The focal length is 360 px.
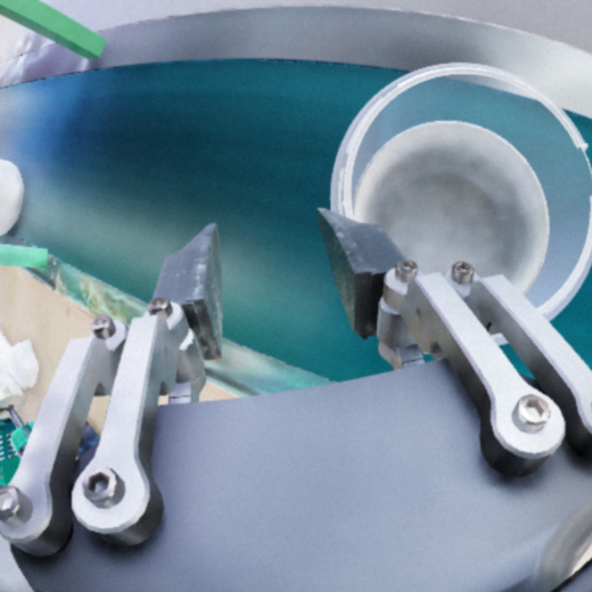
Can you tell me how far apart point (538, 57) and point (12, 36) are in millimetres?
1230

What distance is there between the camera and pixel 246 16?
379 millimetres

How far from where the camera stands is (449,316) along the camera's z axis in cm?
5.6

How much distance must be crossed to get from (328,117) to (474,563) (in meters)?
0.405

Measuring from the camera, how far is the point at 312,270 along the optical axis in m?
0.385

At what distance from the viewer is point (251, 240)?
0.405 metres

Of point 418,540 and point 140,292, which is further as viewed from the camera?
point 140,292

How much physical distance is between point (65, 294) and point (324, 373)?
1.446ft

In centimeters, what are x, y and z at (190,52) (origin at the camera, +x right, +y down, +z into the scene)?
(-14.4, -34.3, 41.0)

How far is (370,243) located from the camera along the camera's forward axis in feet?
0.318

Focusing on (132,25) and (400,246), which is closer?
(400,246)

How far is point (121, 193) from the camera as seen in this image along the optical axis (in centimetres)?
46.7

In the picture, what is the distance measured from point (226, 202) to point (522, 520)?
419 mm

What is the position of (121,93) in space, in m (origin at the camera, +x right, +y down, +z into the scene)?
(-0.276, -0.320, 0.461)

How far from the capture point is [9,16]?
0.967 feet

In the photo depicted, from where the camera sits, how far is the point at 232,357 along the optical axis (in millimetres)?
419

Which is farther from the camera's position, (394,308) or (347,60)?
(347,60)
